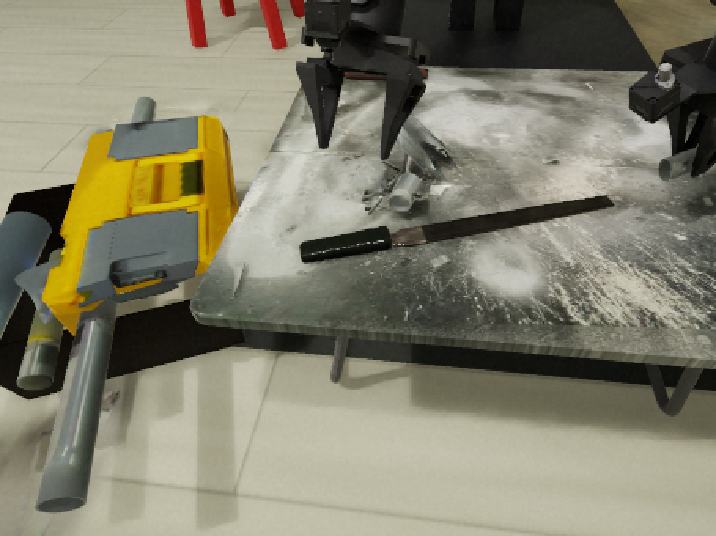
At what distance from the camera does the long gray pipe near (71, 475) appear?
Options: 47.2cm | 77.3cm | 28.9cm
47.2cm
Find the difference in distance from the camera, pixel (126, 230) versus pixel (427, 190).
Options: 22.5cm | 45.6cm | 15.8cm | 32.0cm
15.8cm
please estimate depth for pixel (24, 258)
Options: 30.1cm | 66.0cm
66.0cm
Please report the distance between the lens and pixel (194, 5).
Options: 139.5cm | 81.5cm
139.5cm
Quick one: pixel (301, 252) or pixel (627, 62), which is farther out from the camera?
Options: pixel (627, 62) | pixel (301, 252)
pixel (627, 62)
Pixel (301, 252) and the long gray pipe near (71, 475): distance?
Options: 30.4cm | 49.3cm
30.4cm
